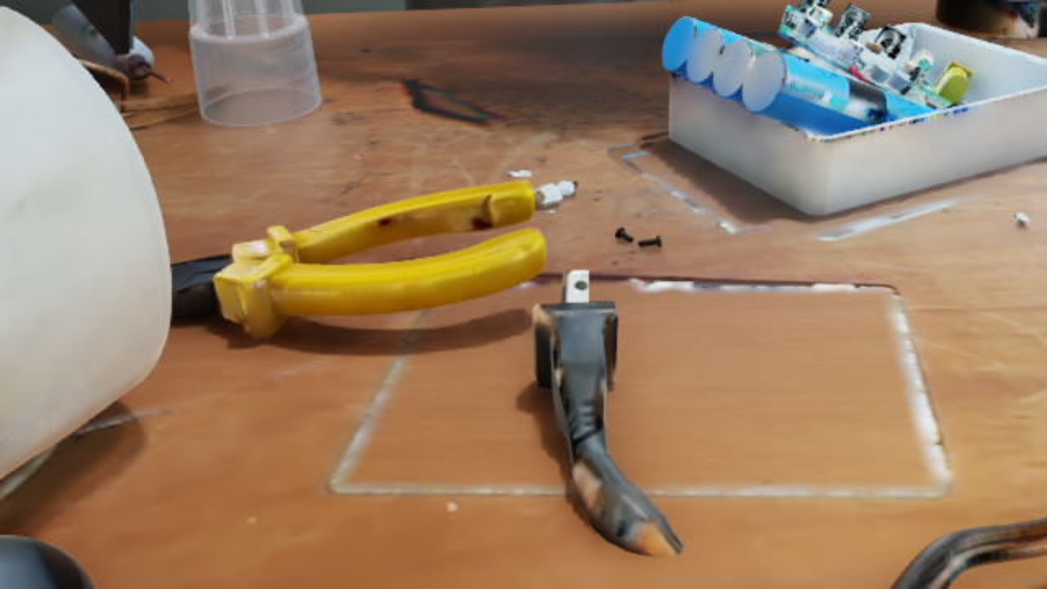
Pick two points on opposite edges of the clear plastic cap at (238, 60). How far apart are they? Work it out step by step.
Physical size ≈ 4.6 cm
Opposite edges: (193, 67), (312, 49)
Size in pixels = √((312 - 193)² + (67 - 49)²) = 120 px
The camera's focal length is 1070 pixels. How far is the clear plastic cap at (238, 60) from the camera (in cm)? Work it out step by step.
Distance = focal length × physical size / size in pixels = 1070 × 4.6 / 120 = 41.0 cm
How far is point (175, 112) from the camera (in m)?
0.44
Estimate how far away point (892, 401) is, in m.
0.24
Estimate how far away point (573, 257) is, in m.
0.31
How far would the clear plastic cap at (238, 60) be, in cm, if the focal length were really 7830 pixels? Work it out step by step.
Distance = focal length × physical size / size in pixels = 7830 × 4.6 / 120 = 300.1 cm
